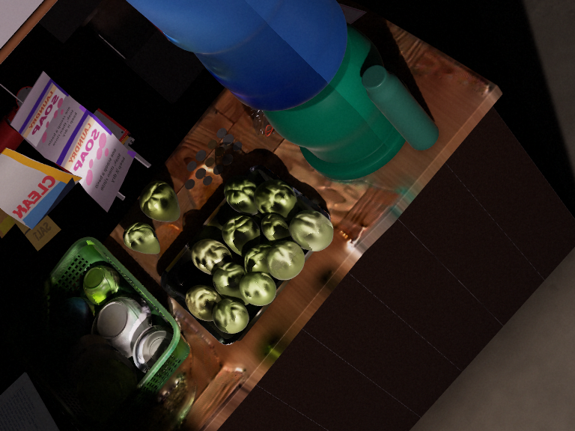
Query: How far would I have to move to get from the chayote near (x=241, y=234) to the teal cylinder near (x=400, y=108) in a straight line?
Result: Looks like 1.3 ft.
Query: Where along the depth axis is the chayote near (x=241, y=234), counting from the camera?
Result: Approximately 8.7 ft.
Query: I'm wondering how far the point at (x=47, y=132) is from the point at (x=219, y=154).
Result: Best guess: 2.3 ft.
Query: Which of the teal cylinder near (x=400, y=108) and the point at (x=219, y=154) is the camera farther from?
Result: The point at (x=219, y=154) is more distant.
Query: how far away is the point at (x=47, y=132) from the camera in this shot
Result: Looks like 7.4 ft.
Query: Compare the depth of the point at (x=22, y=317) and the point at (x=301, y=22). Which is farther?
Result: It would be the point at (x=22, y=317).
